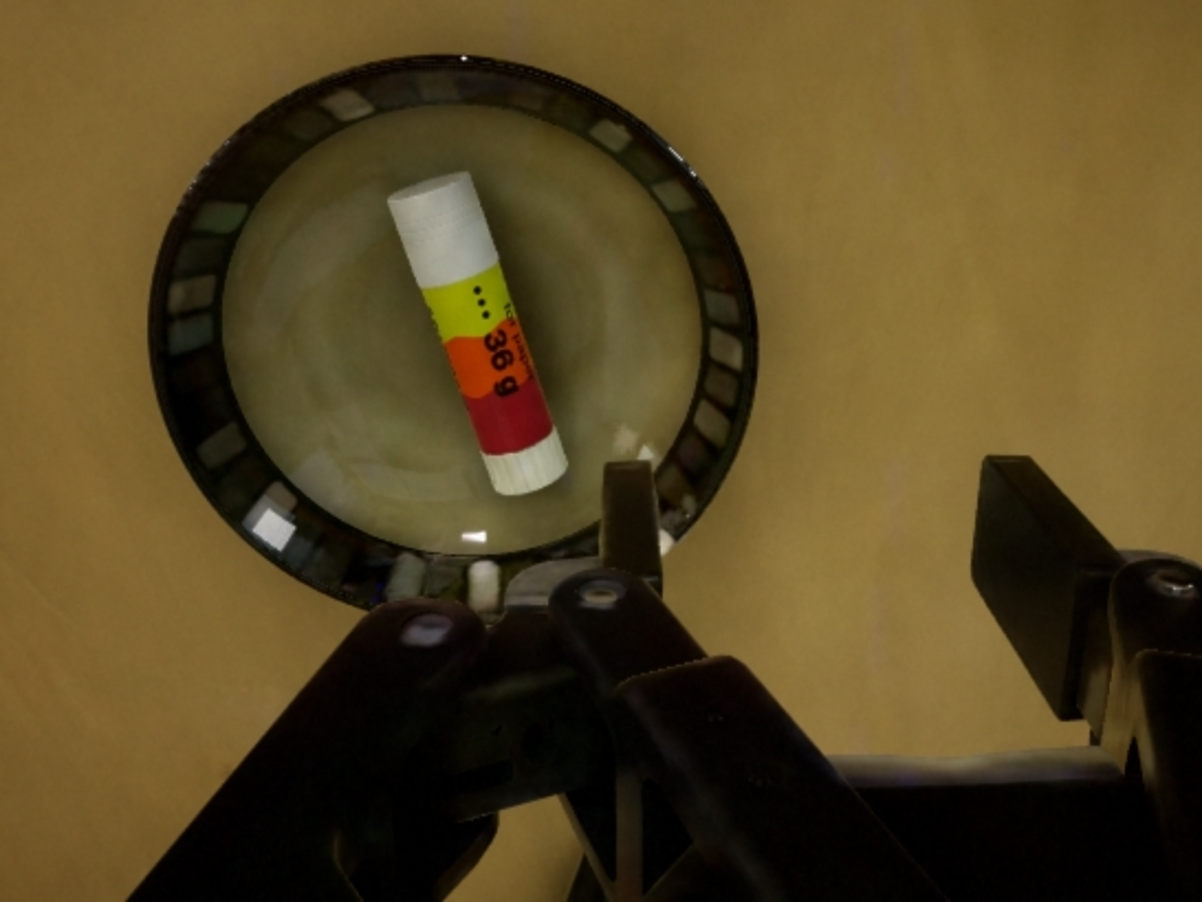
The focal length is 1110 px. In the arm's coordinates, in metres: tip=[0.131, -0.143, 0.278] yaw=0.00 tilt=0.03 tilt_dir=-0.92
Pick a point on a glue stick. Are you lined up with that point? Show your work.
Glue stick: pixel (503, 348)
Spot straight below the gripper: (688, 222)
Gap right in the image ~ -0.063 m
Gap up in the image ~ -0.046 m
Image right, in the arm's axes = (cos(yaw), sin(yaw)) = (cos(0.00), sin(0.00)) = (1.000, 0.000)
Image up, in the arm's axes = (-sin(yaw), cos(yaw)) = (0.000, 1.000)
Move = gap right * image right + gap up * image up = -0.063 * (1.000, 0.000) + (-0.046) * (0.000, 1.000) = (-0.063, -0.046) m
New position = tip + move = (0.131, -0.143) + (-0.063, -0.046) = (0.068, -0.189) m
Distance to move = sqrt((-0.063)**2 + (-0.046)**2) = 0.078 m
Lined up (within 0.02 m)? 0.078 >= 0.02, so no
